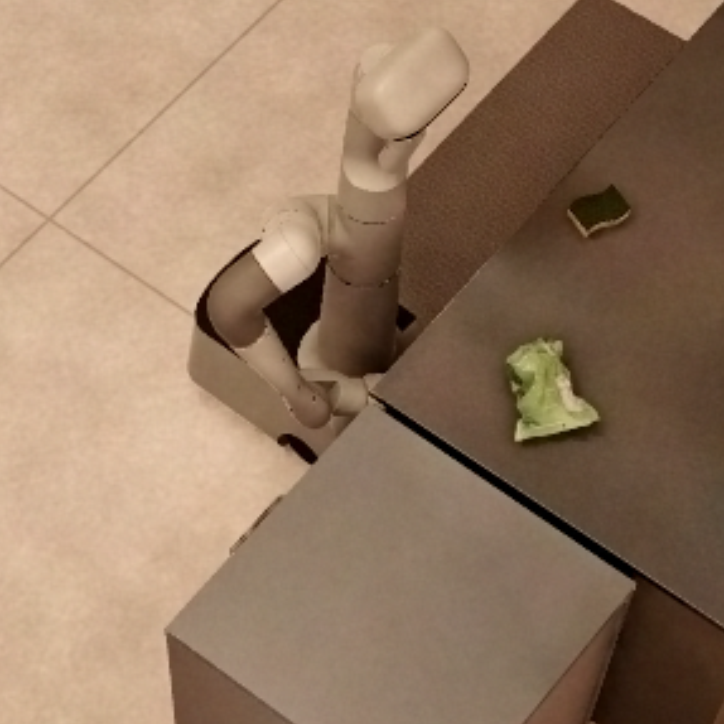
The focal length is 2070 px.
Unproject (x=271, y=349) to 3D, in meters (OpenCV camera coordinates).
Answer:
(-0.174, -0.024, 3.981)

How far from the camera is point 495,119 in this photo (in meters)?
5.445

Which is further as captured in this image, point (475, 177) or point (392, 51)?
point (475, 177)

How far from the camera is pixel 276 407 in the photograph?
4740 millimetres

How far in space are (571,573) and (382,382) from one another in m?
0.528

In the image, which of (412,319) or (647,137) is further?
(412,319)

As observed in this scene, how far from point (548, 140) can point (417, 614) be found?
6.623 feet

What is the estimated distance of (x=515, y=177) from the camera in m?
5.344

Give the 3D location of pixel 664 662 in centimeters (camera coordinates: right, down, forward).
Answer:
(59.2, 58.6, 404.0)

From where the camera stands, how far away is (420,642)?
3690 millimetres

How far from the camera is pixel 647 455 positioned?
153.94 inches

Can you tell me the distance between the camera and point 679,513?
3845mm

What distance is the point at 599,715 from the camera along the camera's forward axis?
4396mm

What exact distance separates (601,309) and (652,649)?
0.673 metres

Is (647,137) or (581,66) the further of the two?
(581,66)

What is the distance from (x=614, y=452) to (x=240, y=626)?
2.578 feet

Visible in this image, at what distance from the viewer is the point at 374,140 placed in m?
4.024

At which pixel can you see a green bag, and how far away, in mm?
[541, 364], 3933 mm
